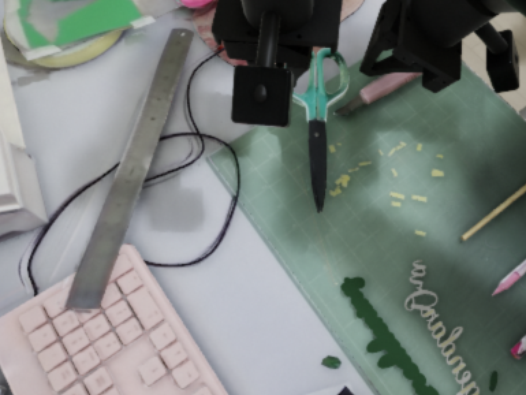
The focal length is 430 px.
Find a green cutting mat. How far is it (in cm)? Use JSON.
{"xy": [489, 148], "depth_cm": 45.3}
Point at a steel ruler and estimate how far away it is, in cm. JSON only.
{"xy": [167, 69], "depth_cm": 48.3}
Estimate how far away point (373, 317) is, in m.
0.384
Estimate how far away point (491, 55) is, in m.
0.386
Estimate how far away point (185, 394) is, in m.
0.350
